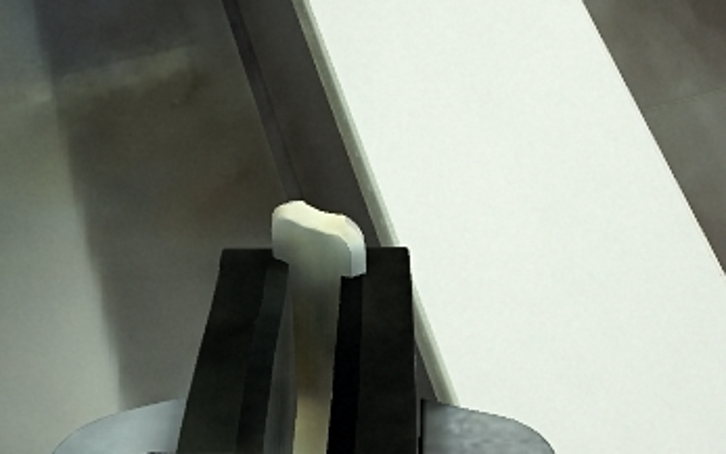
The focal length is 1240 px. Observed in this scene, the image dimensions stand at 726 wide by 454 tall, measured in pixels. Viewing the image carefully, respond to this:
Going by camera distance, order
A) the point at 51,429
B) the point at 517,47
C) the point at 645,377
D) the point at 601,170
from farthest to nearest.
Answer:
the point at 51,429, the point at 517,47, the point at 601,170, the point at 645,377

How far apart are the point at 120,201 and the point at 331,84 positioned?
20.3cm

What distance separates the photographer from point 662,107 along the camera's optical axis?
1442 millimetres

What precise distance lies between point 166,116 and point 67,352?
0.13 m

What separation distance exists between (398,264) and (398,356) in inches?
0.65

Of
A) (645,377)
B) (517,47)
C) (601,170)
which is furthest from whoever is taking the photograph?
(517,47)

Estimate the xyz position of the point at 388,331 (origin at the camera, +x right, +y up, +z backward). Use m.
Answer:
(0.002, -0.010, -0.116)

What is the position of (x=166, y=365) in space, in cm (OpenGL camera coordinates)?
(-8.2, -5.8, -51.6)

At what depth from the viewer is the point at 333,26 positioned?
0.39 metres

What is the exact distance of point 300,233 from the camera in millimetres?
123

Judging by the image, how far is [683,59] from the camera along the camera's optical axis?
4.851 ft

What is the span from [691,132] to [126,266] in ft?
3.32

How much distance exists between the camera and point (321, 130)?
45.1 cm

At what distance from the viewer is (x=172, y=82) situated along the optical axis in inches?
23.35

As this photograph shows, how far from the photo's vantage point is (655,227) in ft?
1.16

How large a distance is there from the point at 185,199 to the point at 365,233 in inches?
6.56

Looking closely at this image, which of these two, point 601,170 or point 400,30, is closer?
point 601,170

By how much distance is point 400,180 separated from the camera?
362mm

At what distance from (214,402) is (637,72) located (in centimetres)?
141.9

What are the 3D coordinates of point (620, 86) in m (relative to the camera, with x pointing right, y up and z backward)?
(0.079, 0.043, -0.379)

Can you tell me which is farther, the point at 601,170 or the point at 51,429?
the point at 51,429

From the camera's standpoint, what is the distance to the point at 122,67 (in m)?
0.60
